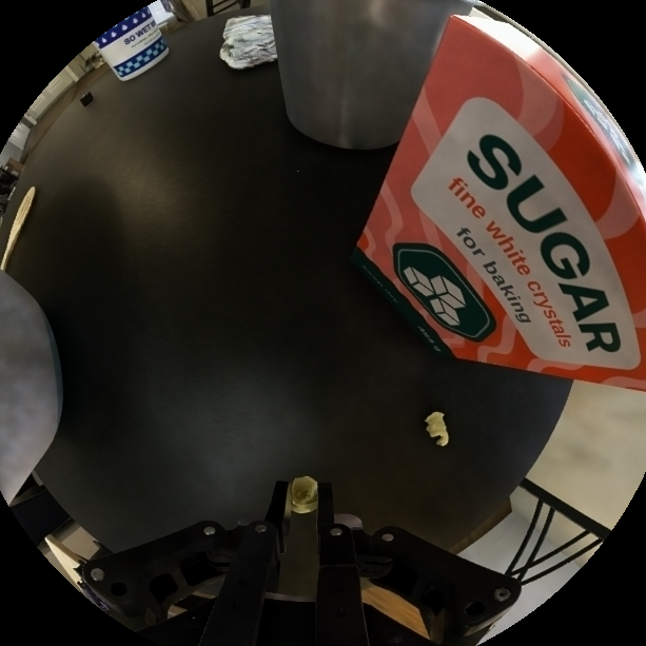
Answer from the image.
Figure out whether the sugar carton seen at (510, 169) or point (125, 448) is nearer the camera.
the sugar carton seen at (510, 169)
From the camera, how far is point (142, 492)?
163mm
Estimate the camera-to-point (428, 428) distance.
165mm
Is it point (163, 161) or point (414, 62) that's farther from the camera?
point (163, 161)
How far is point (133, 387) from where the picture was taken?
168mm
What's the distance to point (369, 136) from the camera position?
162mm
